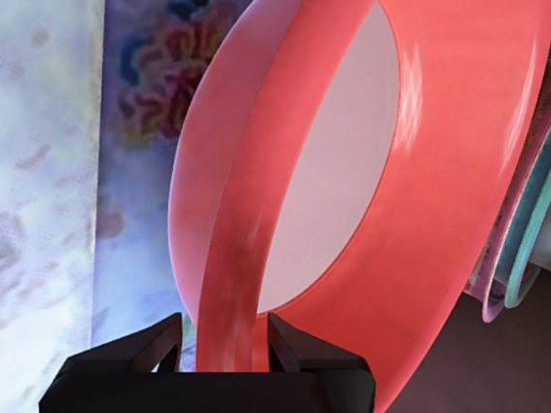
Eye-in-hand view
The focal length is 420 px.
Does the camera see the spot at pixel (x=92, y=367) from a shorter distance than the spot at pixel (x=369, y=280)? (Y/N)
Y.
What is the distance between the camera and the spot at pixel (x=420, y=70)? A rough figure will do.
The spot at pixel (x=420, y=70) is at a depth of 15 in.
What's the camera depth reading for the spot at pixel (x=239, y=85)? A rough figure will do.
The image puts the spot at pixel (x=239, y=85) at a depth of 7 in.
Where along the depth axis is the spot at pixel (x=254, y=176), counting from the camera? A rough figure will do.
The spot at pixel (x=254, y=176) sits 5 in from the camera.
